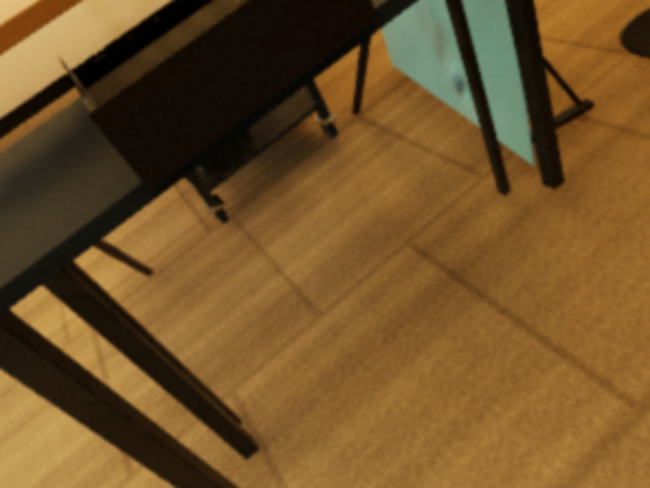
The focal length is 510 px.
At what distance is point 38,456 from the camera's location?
1.196 meters

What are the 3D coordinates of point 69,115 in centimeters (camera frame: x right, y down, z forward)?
(-29.9, -15.2, 54.2)

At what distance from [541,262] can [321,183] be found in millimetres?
609

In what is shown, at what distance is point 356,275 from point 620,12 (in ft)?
3.417

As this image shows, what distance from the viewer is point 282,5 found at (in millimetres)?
343

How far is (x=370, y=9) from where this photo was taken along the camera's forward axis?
38.5 cm

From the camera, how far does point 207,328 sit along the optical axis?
4.100ft

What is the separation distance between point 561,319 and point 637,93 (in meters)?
0.616

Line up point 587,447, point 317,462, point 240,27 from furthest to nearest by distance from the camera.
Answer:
point 317,462 > point 587,447 > point 240,27

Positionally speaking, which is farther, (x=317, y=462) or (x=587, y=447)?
(x=317, y=462)

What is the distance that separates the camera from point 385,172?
4.472ft

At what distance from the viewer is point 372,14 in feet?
1.273

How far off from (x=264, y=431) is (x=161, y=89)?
837mm

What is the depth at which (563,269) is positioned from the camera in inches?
40.05

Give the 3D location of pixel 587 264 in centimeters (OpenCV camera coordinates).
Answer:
(46.3, 2.2, 100.6)

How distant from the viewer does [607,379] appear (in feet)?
2.893

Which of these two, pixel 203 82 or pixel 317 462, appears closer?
pixel 203 82

